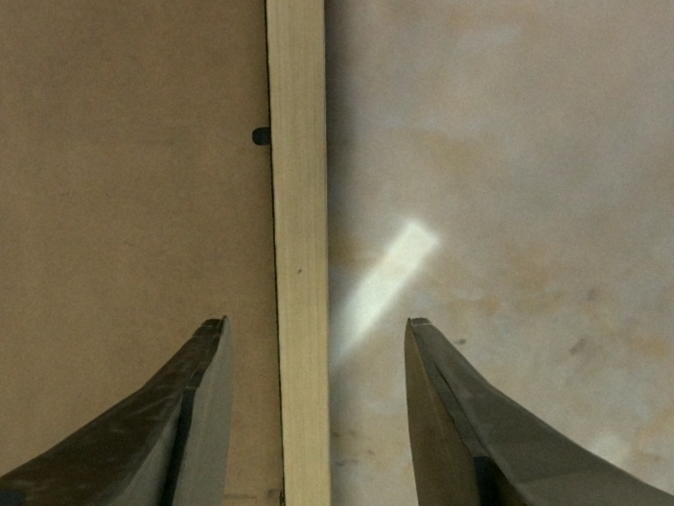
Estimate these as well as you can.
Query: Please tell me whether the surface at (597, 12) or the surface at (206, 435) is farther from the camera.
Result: the surface at (597, 12)
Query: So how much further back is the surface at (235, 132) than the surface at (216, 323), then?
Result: approximately 6.6 centimeters
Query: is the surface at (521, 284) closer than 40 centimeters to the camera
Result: yep
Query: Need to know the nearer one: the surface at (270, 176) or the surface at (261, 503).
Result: the surface at (270, 176)
